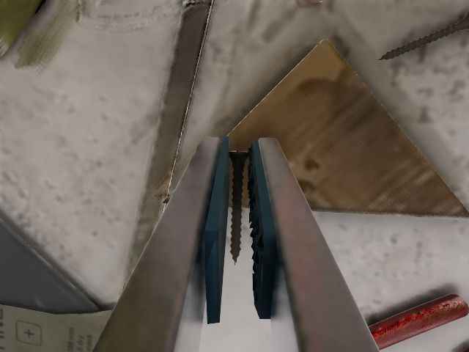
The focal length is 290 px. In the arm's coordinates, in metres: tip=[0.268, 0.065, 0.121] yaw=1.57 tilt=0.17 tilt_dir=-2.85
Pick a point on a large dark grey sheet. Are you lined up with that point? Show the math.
Large dark grey sheet: at (41, 285)
Spot straight below the gripper: (242, 151)
Offset right in the image ≈ -0.113 m
Offset up in the image ≈ -0.080 m
Image right, in the arm's axes = (cos(yaw), sin(yaw)) = (cos(1.57), sin(1.57)) = (0.001, 1.000)
Image up, in the arm's axes = (-sin(yaw), cos(yaw)) = (-1.000, 0.001)
Move = offset right × image right + offset up × image up = -0.113 × (0.001, 1.000) + (-0.080) × (-1.000, 0.001) = (0.080, -0.113) m
New position = tip + move = (0.268, 0.065) + (0.080, -0.113) = (0.348, -0.048) m
Length of the move = √(0.080² + (-0.113)²) = 0.138 m
Lined up (within 0.02 m)? 0.138 ≥ 0.02, so no
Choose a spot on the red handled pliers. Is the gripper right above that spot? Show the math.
Red handled pliers: at (441, 316)
Spot straight below the gripper: (242, 151)
Offset right in the image ≈ 0.099 m
Offset up in the image ≈ -0.081 m
Image right, in the arm's axes = (cos(yaw), sin(yaw)) = (cos(1.57), sin(1.57)) = (0.001, 1.000)
Image up, in the arm's axes = (-sin(yaw), cos(yaw)) = (-1.000, 0.001)
Move = offset right × image right + offset up × image up = 0.099 × (0.001, 1.000) + (-0.081) × (-1.000, 0.001) = (0.081, 0.099) m
New position = tip + move = (0.268, 0.065) + (0.081, 0.099) = (0.349, 0.164) m
Length of the move = √(0.081² + 0.099²) = 0.128 m
Lined up (within 0.02 m)? 0.128 ≥ 0.02, so no
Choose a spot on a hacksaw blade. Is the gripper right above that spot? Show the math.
Hacksaw blade: at (179, 99)
Spot straight below the gripper: (242, 151)
Offset right in the image ≈ -0.030 m
Offset up in the image ≈ 0.022 m
Image right, in the arm's axes = (cos(yaw), sin(yaw)) = (cos(1.57), sin(1.57)) = (0.001, 1.000)
Image up, in the arm's axes = (-sin(yaw), cos(yaw)) = (-1.000, 0.001)
Move = offset right × image right + offset up × image up = -0.030 × (0.001, 1.000) + 0.022 × (-1.000, 0.001) = (-0.022, -0.030) m
New position = tip + move = (0.268, 0.065) + (-0.022, -0.030) = (0.246, 0.035) m
Length of the move = √((-0.022)² + (-0.030)²) = 0.037 m
Lined up (within 0.02 m)? 0.037 ≥ 0.02, so no
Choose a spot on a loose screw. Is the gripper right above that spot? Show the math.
Loose screw: at (391, 55)
Spot straight below the gripper: (242, 151)
Offset right in the image ≈ 0.063 m
Offset up in the image ≈ 0.041 m
Image right, in the arm's axes = (cos(yaw), sin(yaw)) = (cos(1.57), sin(1.57)) = (0.001, 1.000)
Image up, in the arm's axes = (-sin(yaw), cos(yaw)) = (-1.000, 0.001)
Move = offset right × image right + offset up × image up = 0.063 × (0.001, 1.000) + 0.041 × (-1.000, 0.001) = (-0.041, 0.063) m
New position = tip + move = (0.268, 0.065) + (-0.041, 0.063) = (0.227, 0.128) m
Length of the move = √((-0.041)² + 0.063²) = 0.075 m
Lined up (within 0.02 m)? 0.075 ≥ 0.02, so no
